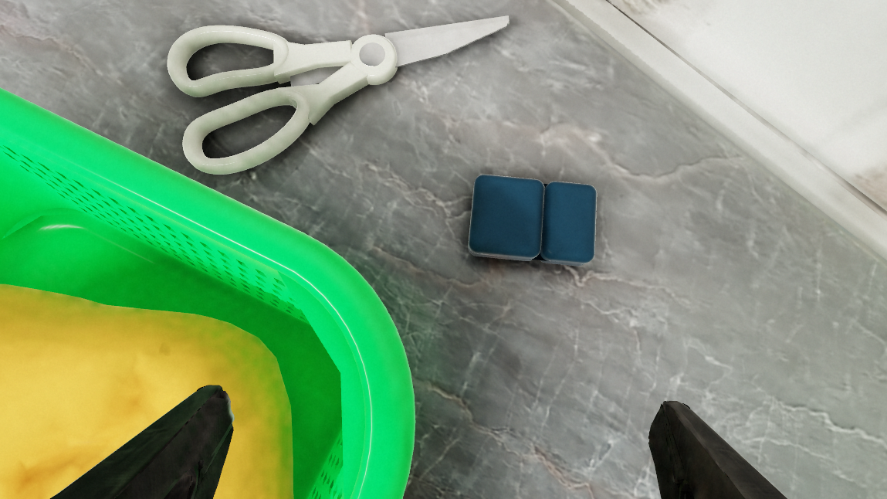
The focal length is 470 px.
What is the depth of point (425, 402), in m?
0.236
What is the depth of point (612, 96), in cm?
27.6
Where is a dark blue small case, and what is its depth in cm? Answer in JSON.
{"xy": [509, 206], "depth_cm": 23.4}
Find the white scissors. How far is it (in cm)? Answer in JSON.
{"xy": [374, 63], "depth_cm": 26.1}
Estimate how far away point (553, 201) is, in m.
0.235
